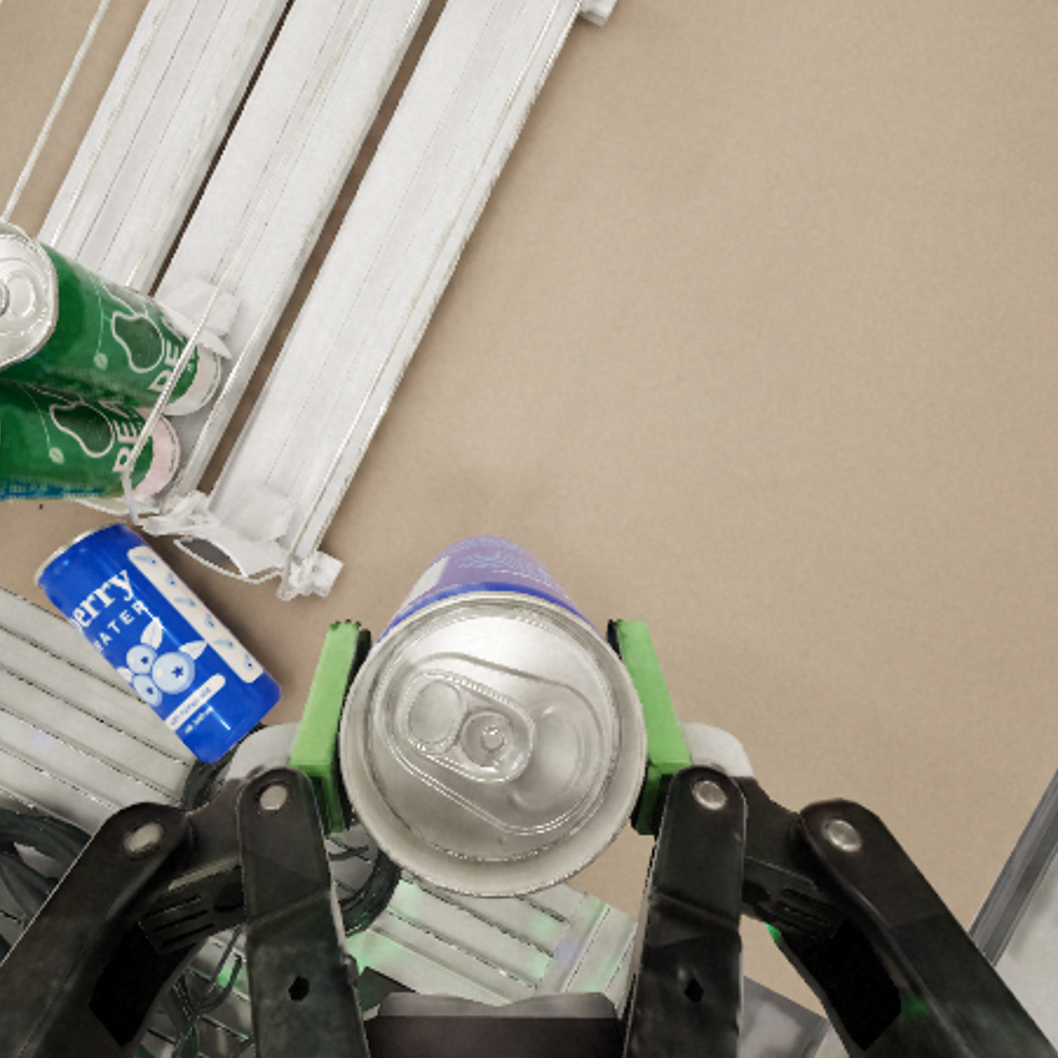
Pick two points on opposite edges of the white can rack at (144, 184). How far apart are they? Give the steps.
Physical size ≈ 21.9 cm
Endpoints: (103, 99), (454, 269)
Size in the image = sqrt((454 - 103)^2 + (269 - 99)^2) = 390 px
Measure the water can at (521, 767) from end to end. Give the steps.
Physical size ≈ 5.2 cm
Endpoints: (385, 631), (605, 851)
Size in the image = sqrt((605 - 385)^2 + (851 - 631)^2) = 311 px
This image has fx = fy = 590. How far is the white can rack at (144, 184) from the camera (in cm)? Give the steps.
Distance from the camera = focal length * physical size / size in the image = 590 * 21.9 / 390 = 33.1 cm
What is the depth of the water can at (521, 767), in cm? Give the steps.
Distance from the camera = focal length * physical size / size in the image = 590 * 5.2 / 311 = 9.9 cm
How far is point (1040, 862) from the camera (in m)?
1.21
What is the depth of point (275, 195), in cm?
33.4
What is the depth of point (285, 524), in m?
0.33
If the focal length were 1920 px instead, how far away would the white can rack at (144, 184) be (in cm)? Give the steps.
Distance from the camera = focal length * physical size / size in the image = 1920 * 21.9 / 390 = 107.8 cm
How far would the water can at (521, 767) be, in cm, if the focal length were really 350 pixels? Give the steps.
Distance from the camera = focal length * physical size / size in the image = 350 * 5.2 / 311 = 5.9 cm
